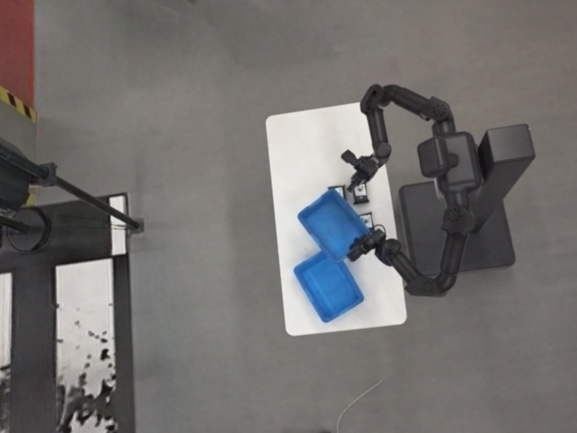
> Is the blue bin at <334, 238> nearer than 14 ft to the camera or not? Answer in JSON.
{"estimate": true}
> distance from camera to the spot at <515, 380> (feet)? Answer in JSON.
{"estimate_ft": 11.1}
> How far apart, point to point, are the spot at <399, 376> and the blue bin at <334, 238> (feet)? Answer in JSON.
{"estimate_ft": 3.7}
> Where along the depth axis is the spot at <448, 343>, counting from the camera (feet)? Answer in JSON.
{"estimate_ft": 11.5}
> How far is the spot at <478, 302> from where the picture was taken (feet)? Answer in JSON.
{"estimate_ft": 11.6}
